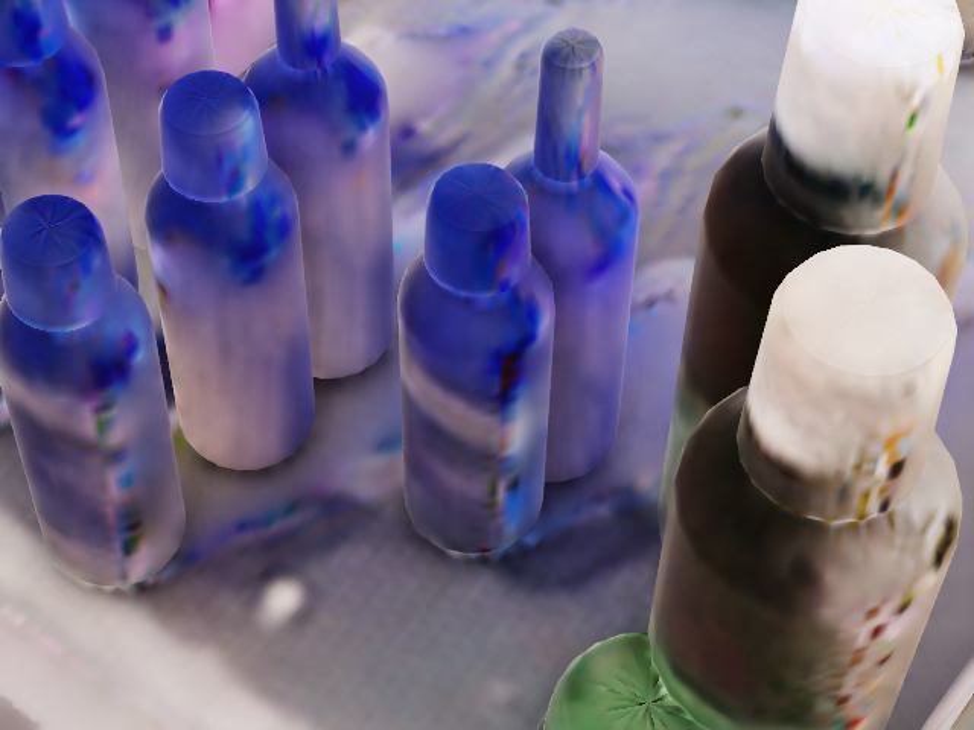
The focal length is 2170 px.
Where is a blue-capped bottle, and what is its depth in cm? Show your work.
Pixel: (204, 234)
Endpoints: (154, 276), (302, 263)
Size in the image = √((302 - 154)² + (276 - 263)²) = 149 px
True size ≈ 2.4 cm
Distance from the camera = focal length × true size / size in the image = 2170 × 2.4 / 149 = 35.0 cm
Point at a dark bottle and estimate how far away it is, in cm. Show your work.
Pixel: (833, 601)
Endpoints: (677, 468), (961, 517)
Size in the image = √((961 - 677)² + (517 - 468)²) = 288 px
True size ≈ 3.8 cm
Distance from the camera = focal length × true size / size in the image = 2170 × 3.8 / 288 = 28.6 cm
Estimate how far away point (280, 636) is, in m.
0.362
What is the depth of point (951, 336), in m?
0.256
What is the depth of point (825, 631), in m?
0.282
